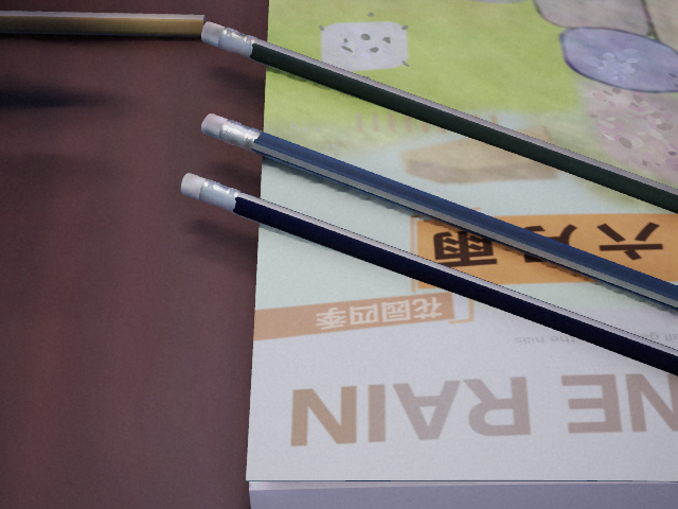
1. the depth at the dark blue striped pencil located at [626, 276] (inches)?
29.1
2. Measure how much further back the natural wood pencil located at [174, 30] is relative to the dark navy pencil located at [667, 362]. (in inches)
4.9
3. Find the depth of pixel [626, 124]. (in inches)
31.0
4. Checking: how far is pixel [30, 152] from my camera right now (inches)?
32.1
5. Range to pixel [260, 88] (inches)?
32.7
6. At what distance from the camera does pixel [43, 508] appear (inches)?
28.4
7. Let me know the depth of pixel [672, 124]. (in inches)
31.0
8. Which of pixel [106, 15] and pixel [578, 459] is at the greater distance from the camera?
pixel [106, 15]
